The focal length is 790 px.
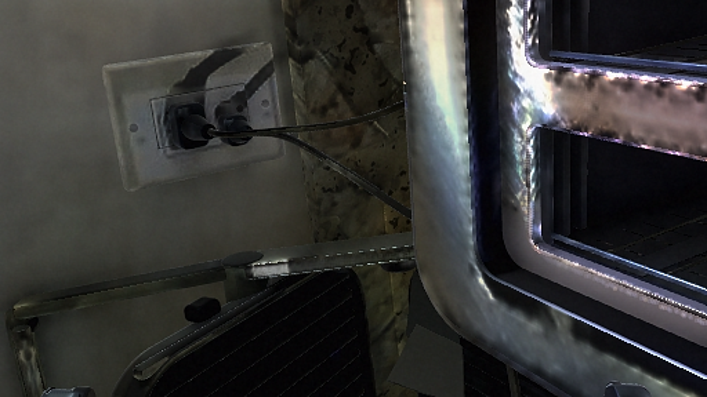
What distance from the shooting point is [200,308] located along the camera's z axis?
0.469 metres

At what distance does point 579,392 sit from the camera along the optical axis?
23.3 centimetres

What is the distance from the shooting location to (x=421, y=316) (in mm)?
398

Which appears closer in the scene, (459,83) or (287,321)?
(459,83)

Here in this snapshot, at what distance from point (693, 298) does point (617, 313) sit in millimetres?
21

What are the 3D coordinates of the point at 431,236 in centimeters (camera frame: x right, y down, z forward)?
(2.8, 1.4, 28.5)

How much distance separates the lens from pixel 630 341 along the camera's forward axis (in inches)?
8.41

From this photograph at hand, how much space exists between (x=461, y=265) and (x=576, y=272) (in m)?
0.044

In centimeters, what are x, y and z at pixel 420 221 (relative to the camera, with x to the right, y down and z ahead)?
(2.4, 0.8, 28.8)

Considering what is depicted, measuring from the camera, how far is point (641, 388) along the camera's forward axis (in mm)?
130

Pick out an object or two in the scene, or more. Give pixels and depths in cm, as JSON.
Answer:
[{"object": "open contact grill", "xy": [289, 339], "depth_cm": 51.1}, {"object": "plug", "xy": [185, 134], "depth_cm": 51.2}]

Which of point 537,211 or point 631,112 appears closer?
point 631,112

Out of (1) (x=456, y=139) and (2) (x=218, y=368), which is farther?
(2) (x=218, y=368)

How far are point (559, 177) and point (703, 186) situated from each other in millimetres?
83

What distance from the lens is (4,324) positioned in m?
0.501

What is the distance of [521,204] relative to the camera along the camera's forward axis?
0.259m

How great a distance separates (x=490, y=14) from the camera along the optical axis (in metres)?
0.247

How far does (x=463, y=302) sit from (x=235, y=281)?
0.818 ft
